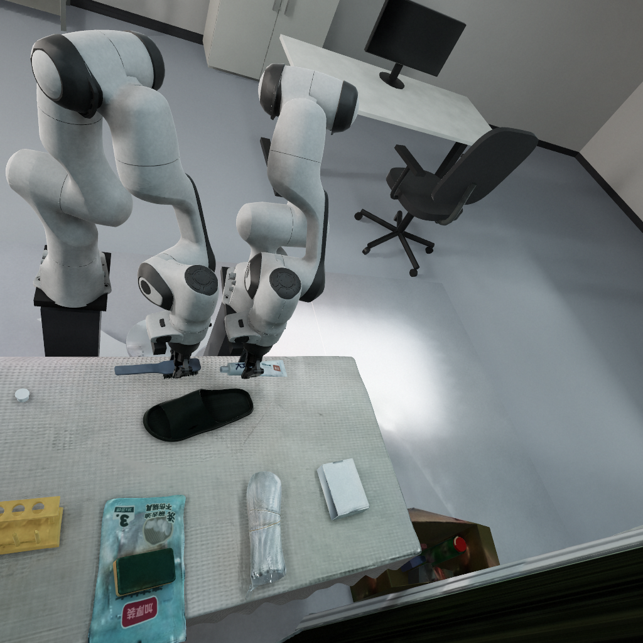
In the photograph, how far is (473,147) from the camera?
2367mm

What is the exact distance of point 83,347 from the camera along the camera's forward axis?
4.426ft

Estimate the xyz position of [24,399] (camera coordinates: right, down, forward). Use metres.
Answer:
(-0.668, 0.175, 1.026)

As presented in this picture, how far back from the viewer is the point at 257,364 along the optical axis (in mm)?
1077

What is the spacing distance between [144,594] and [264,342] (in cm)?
54.5

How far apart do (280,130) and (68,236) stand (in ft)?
1.821

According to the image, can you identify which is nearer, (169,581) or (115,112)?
(115,112)

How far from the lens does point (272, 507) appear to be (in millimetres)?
1027

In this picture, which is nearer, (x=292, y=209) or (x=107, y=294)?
(x=292, y=209)

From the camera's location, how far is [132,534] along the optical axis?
938mm

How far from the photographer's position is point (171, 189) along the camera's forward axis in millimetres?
833

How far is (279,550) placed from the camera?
979 millimetres

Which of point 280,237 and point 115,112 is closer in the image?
point 115,112

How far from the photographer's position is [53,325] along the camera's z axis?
1246 millimetres

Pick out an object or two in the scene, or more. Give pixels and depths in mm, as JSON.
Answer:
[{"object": "white box", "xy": [343, 501], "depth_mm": 1137}, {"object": "yellow test tube rack", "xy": [26, 530], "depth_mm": 881}, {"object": "blue-grey brush", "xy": [134, 369], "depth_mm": 1092}, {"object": "black slipper", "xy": [158, 421], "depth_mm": 1120}]

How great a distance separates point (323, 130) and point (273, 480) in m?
0.777

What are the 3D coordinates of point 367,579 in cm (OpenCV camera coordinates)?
(16.7, 93.4, 165.1)

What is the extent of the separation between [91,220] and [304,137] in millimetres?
502
